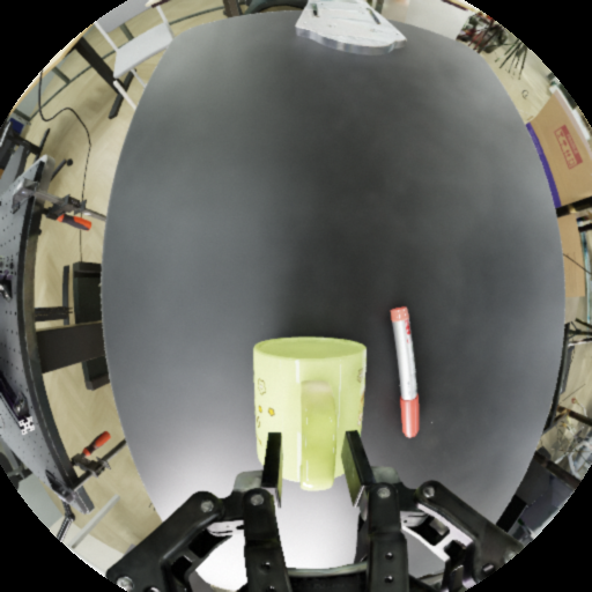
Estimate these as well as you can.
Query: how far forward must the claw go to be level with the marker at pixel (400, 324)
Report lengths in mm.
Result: Roughly 94 mm
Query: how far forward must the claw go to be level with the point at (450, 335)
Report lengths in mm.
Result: Roughly 105 mm
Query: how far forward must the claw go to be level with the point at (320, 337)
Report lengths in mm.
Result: Roughly 110 mm
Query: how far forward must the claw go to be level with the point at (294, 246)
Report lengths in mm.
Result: Roughly 126 mm
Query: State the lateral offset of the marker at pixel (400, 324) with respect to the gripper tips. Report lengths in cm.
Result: 8.5 cm right
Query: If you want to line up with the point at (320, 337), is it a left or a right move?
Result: Right
